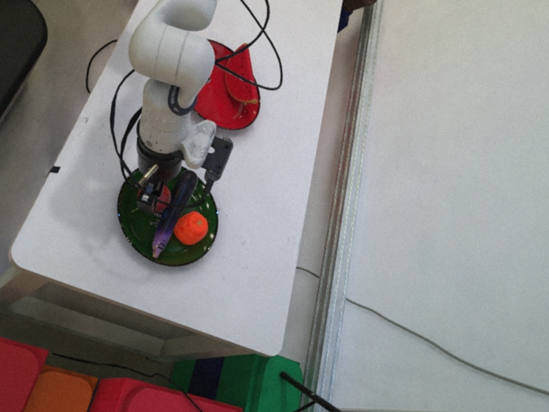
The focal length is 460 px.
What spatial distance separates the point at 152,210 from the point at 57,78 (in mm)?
900

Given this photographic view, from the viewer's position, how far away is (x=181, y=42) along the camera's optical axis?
57.1cm

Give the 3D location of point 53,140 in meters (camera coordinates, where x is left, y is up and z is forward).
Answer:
(0.672, 0.199, 1.436)

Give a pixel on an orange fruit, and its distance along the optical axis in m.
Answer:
(186, 229), 0.949 m

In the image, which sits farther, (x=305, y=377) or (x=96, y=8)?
(x=96, y=8)

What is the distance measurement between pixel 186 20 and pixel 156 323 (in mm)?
1083

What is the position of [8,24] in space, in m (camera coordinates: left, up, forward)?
(0.676, 0.464, 1.207)

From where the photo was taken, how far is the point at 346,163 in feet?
5.052

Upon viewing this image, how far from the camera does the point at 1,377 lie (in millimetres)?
806

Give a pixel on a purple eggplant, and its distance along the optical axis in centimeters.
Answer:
[163,231], 92.4 centimeters

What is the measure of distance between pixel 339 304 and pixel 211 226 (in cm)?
48.9

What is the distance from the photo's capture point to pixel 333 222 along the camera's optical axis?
1.438 m

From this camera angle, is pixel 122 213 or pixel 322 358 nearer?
pixel 122 213

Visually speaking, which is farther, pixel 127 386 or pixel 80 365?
pixel 80 365

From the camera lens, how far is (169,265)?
917 millimetres

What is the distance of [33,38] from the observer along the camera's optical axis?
1.237 m

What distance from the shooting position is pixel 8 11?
1217 mm

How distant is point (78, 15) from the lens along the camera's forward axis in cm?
161.4

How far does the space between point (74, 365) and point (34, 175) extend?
1.817 feet
